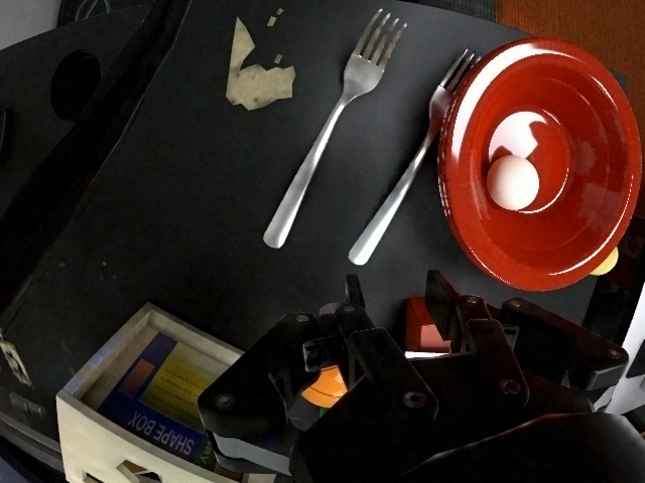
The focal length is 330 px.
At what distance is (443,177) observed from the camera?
18.8cm

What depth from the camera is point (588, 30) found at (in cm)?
76.1

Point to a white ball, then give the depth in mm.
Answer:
(509,174), 194 mm

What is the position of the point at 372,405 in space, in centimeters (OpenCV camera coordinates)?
(1.3, 4.2, 7.8)

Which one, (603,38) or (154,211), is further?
(603,38)

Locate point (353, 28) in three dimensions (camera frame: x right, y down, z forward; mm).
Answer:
(22, -155, 207)

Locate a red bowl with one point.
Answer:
(536,77)

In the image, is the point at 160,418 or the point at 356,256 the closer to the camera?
the point at 160,418

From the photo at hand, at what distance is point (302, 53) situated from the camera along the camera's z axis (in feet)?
0.701

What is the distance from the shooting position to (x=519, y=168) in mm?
191

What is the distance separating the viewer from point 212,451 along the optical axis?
190 millimetres

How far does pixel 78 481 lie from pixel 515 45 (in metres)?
0.461

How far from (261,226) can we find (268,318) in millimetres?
80

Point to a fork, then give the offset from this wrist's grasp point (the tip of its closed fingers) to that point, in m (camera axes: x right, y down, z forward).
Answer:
(361, 74), offset (-0.010, -0.139, 0.037)

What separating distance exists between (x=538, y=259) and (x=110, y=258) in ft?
1.175

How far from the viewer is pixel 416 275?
26.2 centimetres

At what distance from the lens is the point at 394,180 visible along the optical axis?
0.240 metres

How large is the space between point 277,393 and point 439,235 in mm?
205

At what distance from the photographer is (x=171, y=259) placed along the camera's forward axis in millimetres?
262
